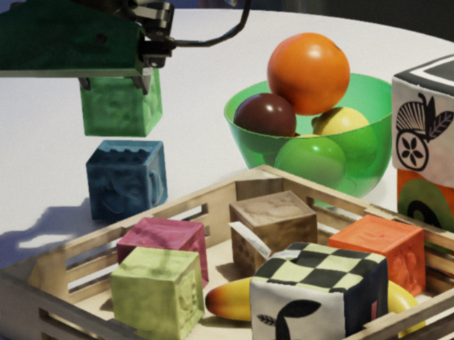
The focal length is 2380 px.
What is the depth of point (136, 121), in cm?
197.0
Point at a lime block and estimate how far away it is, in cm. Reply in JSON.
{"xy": [169, 298], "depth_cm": 179.3}
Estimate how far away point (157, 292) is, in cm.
179.5
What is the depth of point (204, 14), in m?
2.521
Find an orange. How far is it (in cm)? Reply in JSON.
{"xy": [321, 63], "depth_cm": 202.0}
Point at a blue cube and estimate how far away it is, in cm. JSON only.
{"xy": [118, 181], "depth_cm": 201.3}
